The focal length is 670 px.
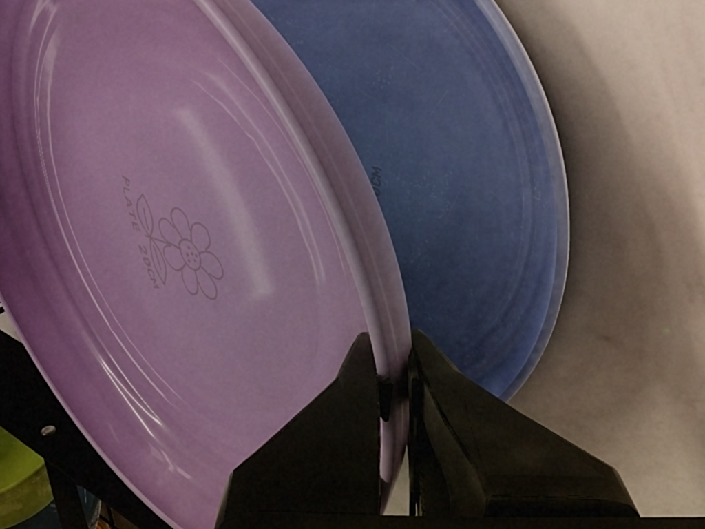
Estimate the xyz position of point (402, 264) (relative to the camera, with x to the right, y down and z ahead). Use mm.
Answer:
(18, 0, 248)

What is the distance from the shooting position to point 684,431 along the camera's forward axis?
0.704ft

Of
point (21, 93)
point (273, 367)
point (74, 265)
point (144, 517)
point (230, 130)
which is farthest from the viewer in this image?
point (144, 517)

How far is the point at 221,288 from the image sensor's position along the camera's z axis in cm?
20.1

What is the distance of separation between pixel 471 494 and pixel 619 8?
5.43 inches

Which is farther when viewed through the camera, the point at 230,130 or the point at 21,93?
the point at 21,93

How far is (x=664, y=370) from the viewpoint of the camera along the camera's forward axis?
0.687ft

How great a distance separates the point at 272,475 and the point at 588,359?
6.45 inches

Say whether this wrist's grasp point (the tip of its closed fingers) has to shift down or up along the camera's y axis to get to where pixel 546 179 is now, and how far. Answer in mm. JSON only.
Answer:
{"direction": "up", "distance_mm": 47}

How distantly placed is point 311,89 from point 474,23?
84mm

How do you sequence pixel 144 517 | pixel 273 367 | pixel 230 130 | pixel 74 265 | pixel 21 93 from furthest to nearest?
pixel 144 517
pixel 74 265
pixel 21 93
pixel 273 367
pixel 230 130

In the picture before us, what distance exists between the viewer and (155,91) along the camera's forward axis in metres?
0.181

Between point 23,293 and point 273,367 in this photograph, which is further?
point 23,293

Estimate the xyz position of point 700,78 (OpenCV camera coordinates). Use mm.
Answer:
(88, -47, 169)

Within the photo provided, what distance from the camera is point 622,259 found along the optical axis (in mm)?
202

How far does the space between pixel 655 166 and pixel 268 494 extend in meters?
0.149

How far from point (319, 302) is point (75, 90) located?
0.107 metres

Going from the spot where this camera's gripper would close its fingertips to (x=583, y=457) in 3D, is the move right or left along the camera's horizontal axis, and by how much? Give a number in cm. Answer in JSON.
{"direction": "right", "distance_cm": 2.2}

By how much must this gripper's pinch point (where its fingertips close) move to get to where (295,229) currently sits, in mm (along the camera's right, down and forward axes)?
(-23, -32, 5)

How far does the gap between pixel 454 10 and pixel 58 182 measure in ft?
0.492

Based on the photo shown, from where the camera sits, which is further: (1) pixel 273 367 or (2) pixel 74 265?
(2) pixel 74 265

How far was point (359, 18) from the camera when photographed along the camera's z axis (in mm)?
214

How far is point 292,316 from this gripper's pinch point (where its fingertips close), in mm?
34

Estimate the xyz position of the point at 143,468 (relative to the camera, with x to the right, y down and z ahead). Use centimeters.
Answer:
(-7.8, 7.7, 25.2)

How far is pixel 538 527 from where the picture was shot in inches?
3.14

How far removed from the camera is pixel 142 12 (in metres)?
0.171

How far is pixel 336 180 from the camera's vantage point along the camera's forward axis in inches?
4.66
